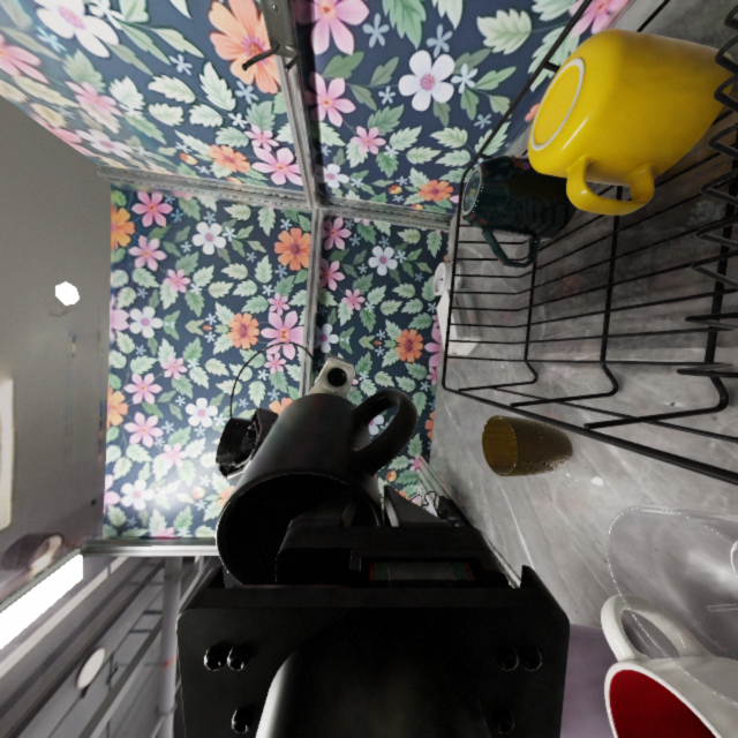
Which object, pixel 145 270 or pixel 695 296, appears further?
pixel 145 270

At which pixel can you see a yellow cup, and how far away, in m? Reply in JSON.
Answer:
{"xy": [610, 117], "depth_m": 0.182}

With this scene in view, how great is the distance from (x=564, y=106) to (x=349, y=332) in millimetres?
646

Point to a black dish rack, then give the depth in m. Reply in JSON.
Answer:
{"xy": [700, 467], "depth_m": 0.117}

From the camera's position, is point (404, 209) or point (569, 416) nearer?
point (569, 416)

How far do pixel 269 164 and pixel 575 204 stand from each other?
26.53 inches

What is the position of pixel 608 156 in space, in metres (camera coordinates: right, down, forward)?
(0.187, -0.166, 0.201)

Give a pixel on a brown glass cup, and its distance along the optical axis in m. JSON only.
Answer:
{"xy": [548, 445], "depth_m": 0.295}

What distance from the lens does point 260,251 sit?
0.755 metres

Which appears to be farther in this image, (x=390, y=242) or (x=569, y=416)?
(x=390, y=242)

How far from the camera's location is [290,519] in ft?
0.583

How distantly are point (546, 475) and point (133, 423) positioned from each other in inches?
39.61

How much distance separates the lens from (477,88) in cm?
41.3

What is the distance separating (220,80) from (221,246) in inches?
15.13

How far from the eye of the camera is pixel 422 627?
0.067 m

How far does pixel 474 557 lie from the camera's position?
80 millimetres

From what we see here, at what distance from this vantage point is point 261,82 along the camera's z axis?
0.428m

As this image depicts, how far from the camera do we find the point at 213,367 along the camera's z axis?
30.17 inches

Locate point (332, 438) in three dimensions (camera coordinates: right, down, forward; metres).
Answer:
(-0.020, 0.039, 0.145)

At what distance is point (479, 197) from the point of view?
0.296m
